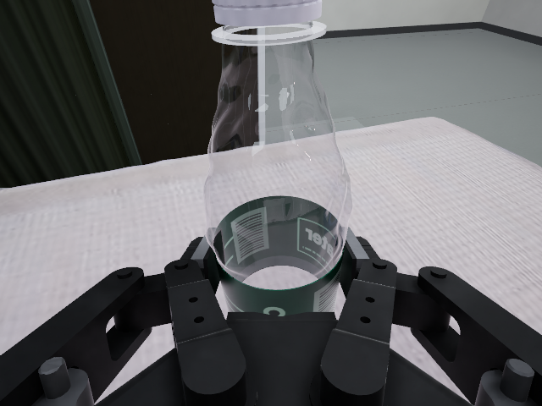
Q: how far apart the spot at pixel column 201, row 312 and the spot at pixel column 525, row 337
a. 8 cm b. 17 cm
A: a
Q: I'd like the distance from the camera to the spot at pixel column 295, row 17.
a. 4 cm b. 13 cm c. 7 cm d. 2 cm
A: c
Q: How far back from the lens is the spot at pixel column 221, row 322?
a. 7 cm b. 11 cm
A: a
Q: I'd like the distance from the camera to the spot at pixel column 163, row 304.
a. 11 cm b. 38 cm c. 20 cm d. 6 cm
A: a
Q: Between the spot at pixel column 191, row 278 and the spot at pixel column 425, row 377, which is at greater depth?
a. the spot at pixel column 191, row 278 b. the spot at pixel column 425, row 377
A: a
